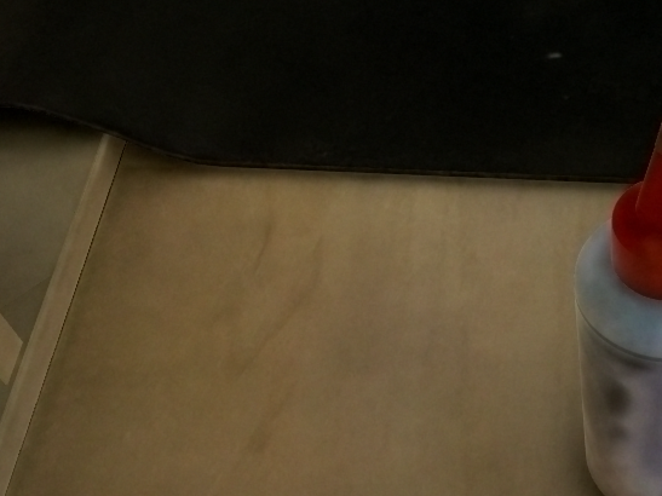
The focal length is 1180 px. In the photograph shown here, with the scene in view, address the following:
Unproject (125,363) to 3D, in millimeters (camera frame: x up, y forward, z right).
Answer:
(-41, 415, -73)

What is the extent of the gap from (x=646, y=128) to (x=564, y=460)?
130mm

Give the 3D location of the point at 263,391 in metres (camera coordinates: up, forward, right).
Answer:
(-0.048, 0.397, -0.023)

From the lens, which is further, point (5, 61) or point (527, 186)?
point (5, 61)

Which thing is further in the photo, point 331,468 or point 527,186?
point 527,186

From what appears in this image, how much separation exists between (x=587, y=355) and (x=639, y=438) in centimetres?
2.9

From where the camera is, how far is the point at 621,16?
18.12 inches

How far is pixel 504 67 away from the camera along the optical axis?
0.457 metres

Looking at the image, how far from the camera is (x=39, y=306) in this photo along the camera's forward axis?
1.361 feet

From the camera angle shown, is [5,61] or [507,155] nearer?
[507,155]

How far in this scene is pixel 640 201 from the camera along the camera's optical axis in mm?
257

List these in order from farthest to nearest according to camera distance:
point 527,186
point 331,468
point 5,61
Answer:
1. point 5,61
2. point 527,186
3. point 331,468

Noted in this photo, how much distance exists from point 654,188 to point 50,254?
0.807 ft

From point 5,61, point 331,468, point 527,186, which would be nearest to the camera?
point 331,468

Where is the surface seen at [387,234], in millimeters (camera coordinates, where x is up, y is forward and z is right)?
(5, 426, 20)

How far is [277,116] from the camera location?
46.5 cm

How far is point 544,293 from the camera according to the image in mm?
399

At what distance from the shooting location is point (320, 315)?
1.348ft

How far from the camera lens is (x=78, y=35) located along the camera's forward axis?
0.476 metres

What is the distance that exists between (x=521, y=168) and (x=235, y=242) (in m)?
0.106

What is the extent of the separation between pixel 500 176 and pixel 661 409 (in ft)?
0.502

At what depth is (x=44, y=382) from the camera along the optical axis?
0.416 m

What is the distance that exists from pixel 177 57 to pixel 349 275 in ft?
0.428
